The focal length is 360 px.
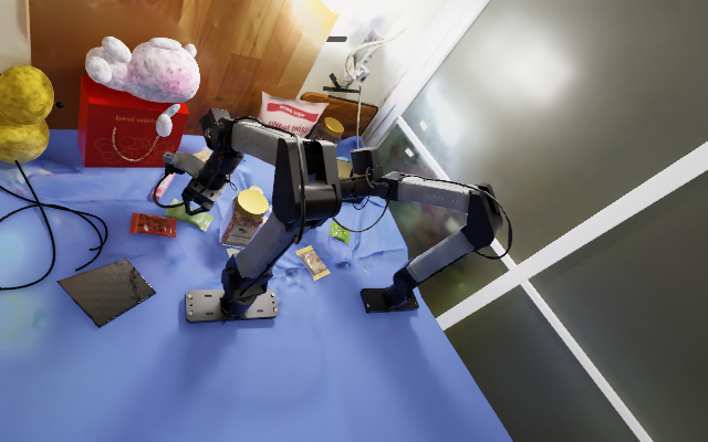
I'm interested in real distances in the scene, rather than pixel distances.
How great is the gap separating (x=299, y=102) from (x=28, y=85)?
639 mm

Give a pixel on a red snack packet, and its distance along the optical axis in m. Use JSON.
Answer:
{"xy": [138, 227], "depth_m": 0.804}

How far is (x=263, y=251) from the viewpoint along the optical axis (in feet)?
2.09

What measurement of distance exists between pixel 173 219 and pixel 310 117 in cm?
53.4

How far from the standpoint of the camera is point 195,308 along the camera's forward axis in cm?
74.9

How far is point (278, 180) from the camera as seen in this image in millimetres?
546

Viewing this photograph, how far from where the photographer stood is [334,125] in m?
1.24

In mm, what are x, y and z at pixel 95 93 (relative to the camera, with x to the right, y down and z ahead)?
(-526, -260, 740)

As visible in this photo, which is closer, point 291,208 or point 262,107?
point 291,208

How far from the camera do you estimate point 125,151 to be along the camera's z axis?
85.1 centimetres

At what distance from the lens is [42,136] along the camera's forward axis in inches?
28.77

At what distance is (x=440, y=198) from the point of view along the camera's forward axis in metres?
0.85

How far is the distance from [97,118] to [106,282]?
0.34 meters

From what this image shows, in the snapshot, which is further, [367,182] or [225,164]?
[367,182]

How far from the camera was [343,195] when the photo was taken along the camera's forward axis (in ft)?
3.18

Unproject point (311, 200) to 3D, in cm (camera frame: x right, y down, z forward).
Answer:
(-6.3, -3.0, 53.9)

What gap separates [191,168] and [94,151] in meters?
0.24
